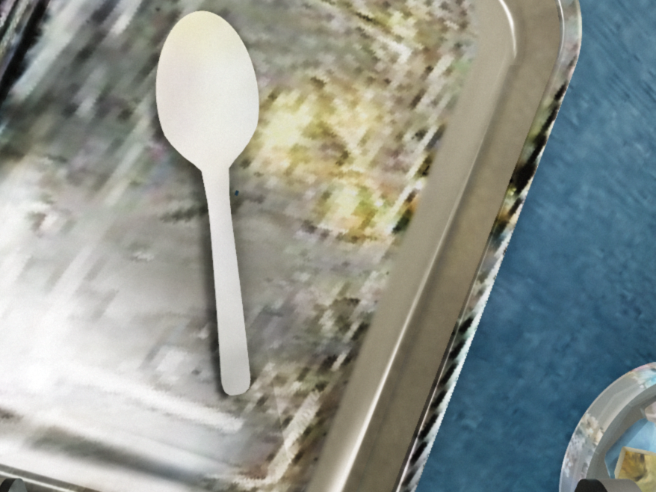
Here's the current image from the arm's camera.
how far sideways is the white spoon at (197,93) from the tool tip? Left 2.9 cm.
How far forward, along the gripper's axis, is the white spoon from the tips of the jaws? 13.3 cm.
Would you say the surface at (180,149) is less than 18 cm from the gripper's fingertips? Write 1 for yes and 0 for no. 1
